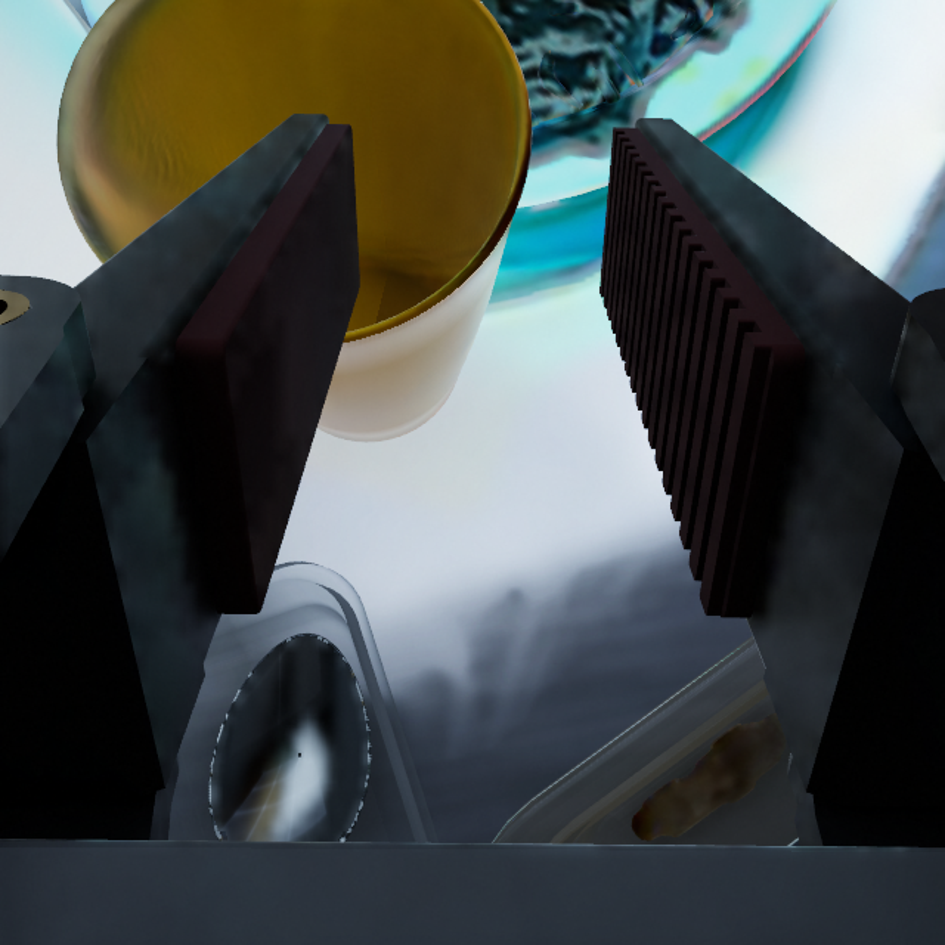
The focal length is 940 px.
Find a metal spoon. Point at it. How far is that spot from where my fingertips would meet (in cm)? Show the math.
Where the fingertips would meet: at (480, 214), depth ≈ 12.0 cm
Metal spoon: at (304, 713), depth ≈ 24.5 cm
Forward = object depth - fingertip depth = 24.5 - 12.0 = 12.5 cm
Right of the fingertips ≈ -4.5 cm
Down from the fingertips ≈ 9.6 cm
Distance = √(forward² + right² + down²) = √(12.5² + (-4.5)² + 9.6²) = 16.4 cm
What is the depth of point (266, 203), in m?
0.082
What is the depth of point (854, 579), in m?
0.049
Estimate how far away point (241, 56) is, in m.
0.179
